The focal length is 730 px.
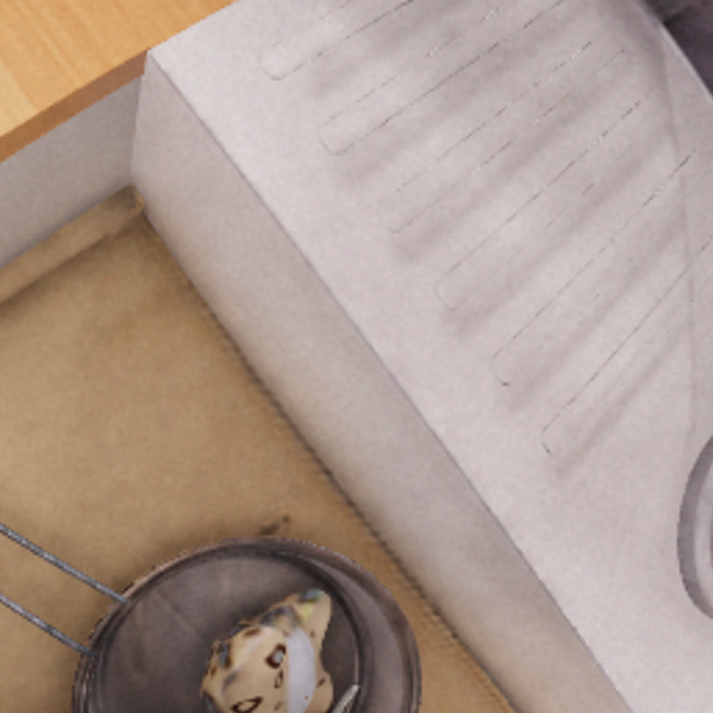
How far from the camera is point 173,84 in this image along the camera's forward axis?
120mm

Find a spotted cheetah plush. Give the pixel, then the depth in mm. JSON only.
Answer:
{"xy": [278, 694], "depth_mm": 177}

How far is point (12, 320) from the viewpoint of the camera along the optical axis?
0.20m

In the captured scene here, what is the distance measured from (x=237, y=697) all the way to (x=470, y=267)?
0.385 feet

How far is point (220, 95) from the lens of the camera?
0.12 meters

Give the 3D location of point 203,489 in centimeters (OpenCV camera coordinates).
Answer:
(-4.5, 4.0, 21.3)

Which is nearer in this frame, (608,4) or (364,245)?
(364,245)

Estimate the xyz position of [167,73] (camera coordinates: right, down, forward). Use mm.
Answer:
(-33, -50, 120)

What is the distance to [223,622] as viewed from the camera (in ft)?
0.68

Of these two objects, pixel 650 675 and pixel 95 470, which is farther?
pixel 95 470

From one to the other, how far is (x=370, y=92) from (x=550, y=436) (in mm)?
75

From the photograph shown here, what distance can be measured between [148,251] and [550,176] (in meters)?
0.13

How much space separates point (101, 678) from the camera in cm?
19.2

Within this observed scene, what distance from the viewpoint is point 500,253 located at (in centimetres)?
13.8

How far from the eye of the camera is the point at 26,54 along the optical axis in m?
0.11

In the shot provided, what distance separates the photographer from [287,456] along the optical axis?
0.22 meters

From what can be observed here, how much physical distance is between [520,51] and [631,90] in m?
0.03

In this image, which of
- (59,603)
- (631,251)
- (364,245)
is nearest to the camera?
(364,245)
